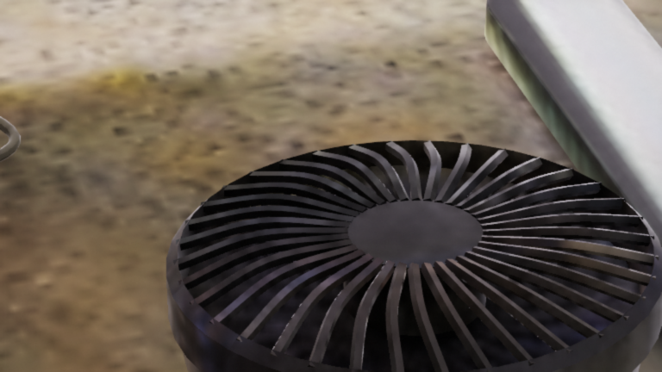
Query: Pixel x=465, y=107 and pixel x=120, y=292: distance?
Options: 0.229 m | 0.113 m
Result: 0.229 m
Query: Tell me how far into the scene pixel x=144, y=176 sits, measured from the camera.
Options: 4.891 m | 1.932 m | 3.074 m | 1.215 m
Result: 1.215 m
Query: Guess how far pixel x=120, y=292 is from the lens.
Options: 0.638 m | 2.033 m | 1.139 m | 3.628 m
Result: 1.139 m
Query: What depth does the camera see pixel x=202, y=37 at?
Options: 2.689 m | 0.647 m | 0.318 m | 1.319 m
Result: 1.319 m
Query: Is pixel x=249, y=204 nearer the camera than pixel x=465, y=107, or is it the reverse?
Options: pixel x=465, y=107 | pixel x=249, y=204
Result: pixel x=249, y=204
Query: Between pixel x=202, y=37 and pixel x=451, y=332, what's the distance?
Options: 0.339 m | 0.965 m | 0.681 m | 0.480 m
Result: 0.339 m
Query: Can you tell how far pixel x=155, y=338 is from the camera?
Options: 1.113 m | 5.017 m | 3.037 m | 1.838 m
Result: 1.113 m
